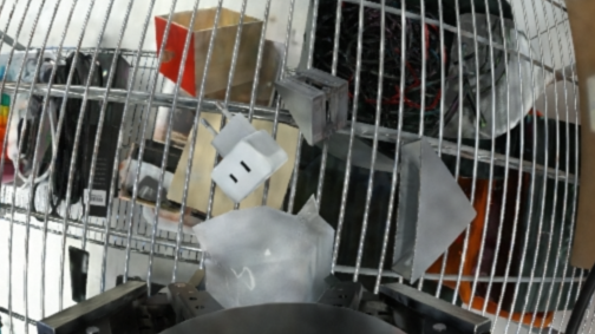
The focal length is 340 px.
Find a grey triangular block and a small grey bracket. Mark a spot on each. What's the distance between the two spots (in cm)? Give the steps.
Grey triangular block: at (440, 222), depth ≈ 21.6 cm
Small grey bracket: at (334, 87), depth ≈ 22.9 cm
Difference across the image ≈ 12.1 cm
Depth difference = 22.9 − 21.6 = 1.3 cm
Total distance = √(difference across the image² + depth difference²) = √(12.1² + 1.3²) = 12.2 cm
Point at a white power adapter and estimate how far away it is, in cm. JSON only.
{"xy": [241, 167], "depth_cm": 21.8}
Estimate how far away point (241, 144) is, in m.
0.21
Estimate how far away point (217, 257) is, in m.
0.13
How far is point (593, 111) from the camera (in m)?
0.24
